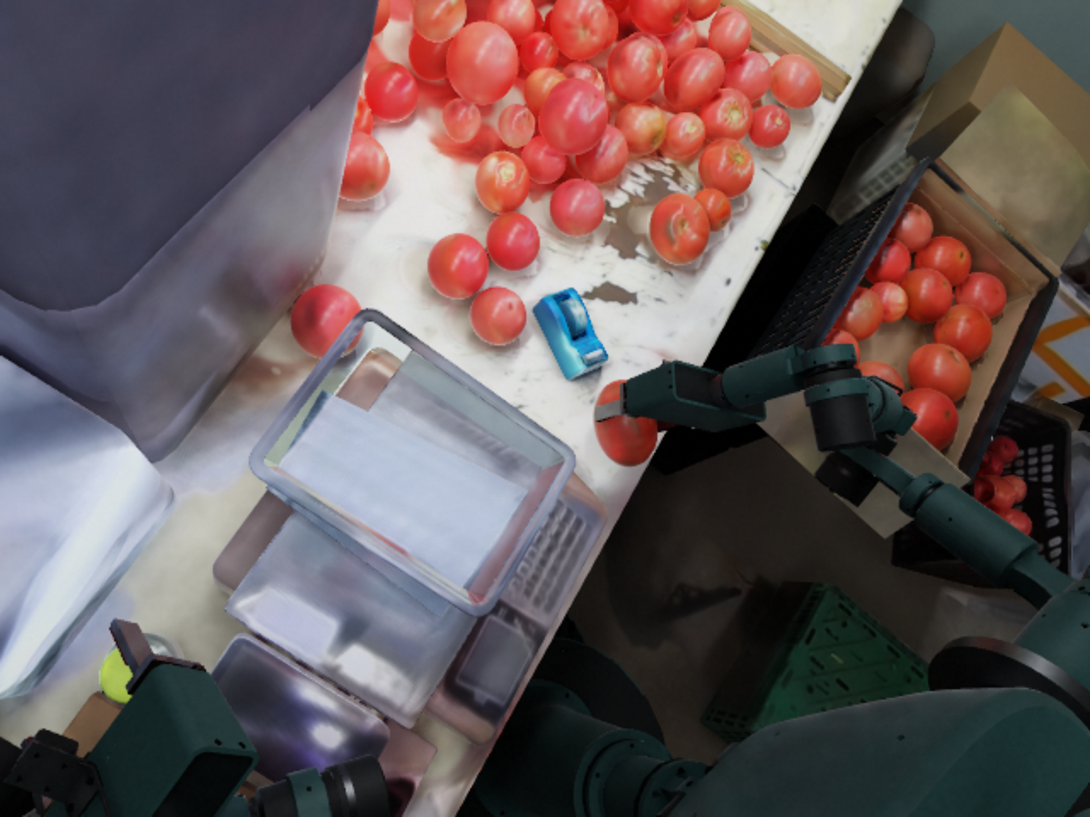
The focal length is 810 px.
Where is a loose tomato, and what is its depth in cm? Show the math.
Location: (675, 245)
Edges: (679, 194), (679, 265)
Span in the image = 265 - 194 = 71 px
Real span ~ 9.7 cm
Distance = focal length * real span / span in the image = 810 * 9.7 / 71 = 110.7 cm
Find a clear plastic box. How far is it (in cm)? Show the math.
Location: (372, 492)
Edges: (303, 383), (527, 549)
Span in the image = sqrt((527 - 303)**2 + (549 - 383)**2) = 279 px
Real span ~ 27.6 cm
Distance = focal length * real span / span in the image = 810 * 27.6 / 279 = 80.1 cm
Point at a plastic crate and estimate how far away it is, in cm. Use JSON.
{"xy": [833, 305], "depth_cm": 122.0}
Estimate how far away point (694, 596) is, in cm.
194.0
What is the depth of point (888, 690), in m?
1.833
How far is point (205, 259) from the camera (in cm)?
60.1
